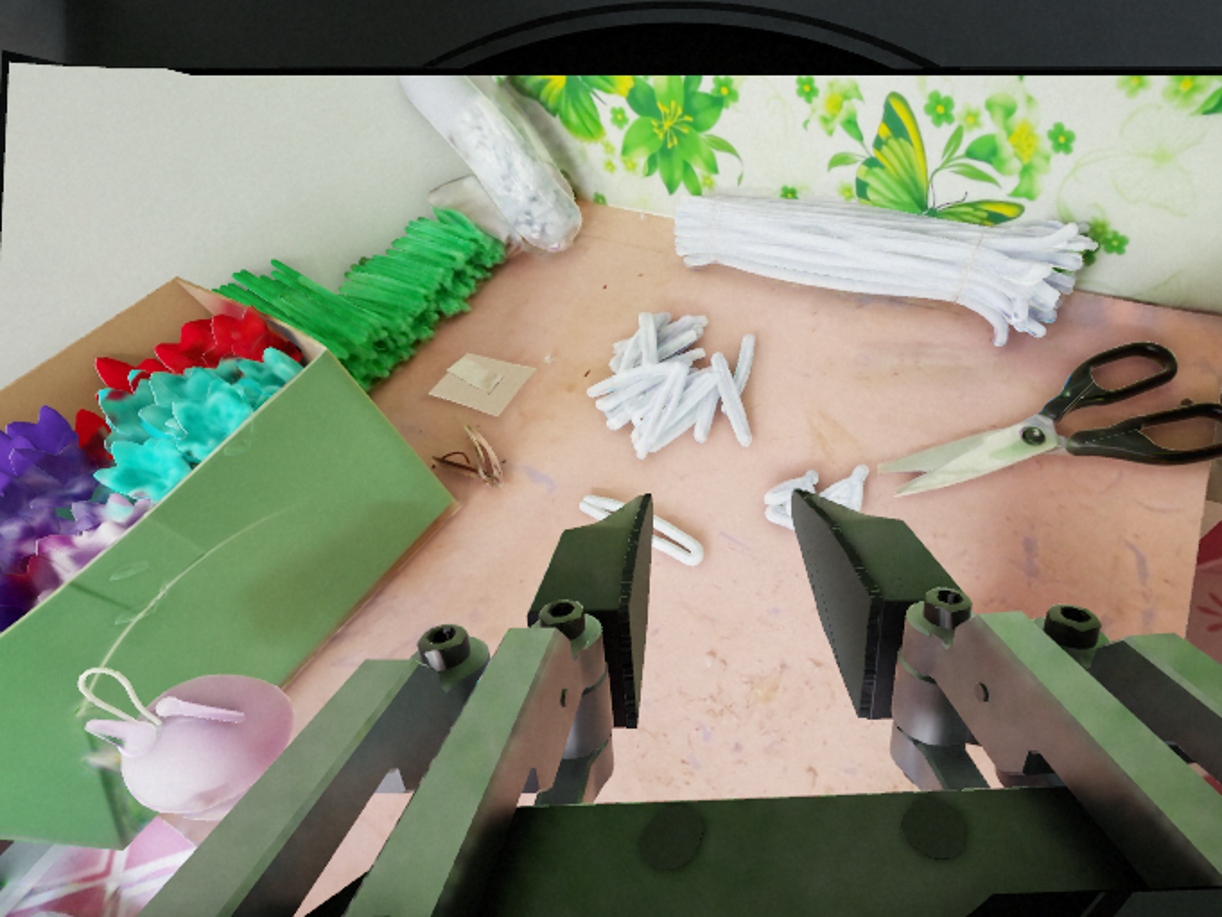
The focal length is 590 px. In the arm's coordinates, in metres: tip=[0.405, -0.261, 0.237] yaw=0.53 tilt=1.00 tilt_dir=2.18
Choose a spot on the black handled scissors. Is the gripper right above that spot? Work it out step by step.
Black handled scissors: pixel (1014, 444)
Spot straight below the gripper: (758, 727)
Gap right in the image ≈ 0.178 m
Gap up in the image ≈ 0.161 m
Image right, in the arm's axes = (cos(yaw), sin(yaw)) = (cos(0.53), sin(0.53)) = (0.863, 0.506)
Image up, in the arm's axes = (-sin(yaw), cos(yaw)) = (-0.506, 0.863)
Move = gap right × image right + gap up × image up = 0.178 × (0.863, 0.506) + 0.161 × (-0.506, 0.863) = (0.072, 0.229) m
Target = tip + move = (0.405, -0.261) + (0.072, 0.229) = (0.477, -0.032) m
Length of the move = √(0.072² + 0.229²) = 0.240 m
Lined up (within 0.02 m)? 0.240 ≥ 0.02, so no
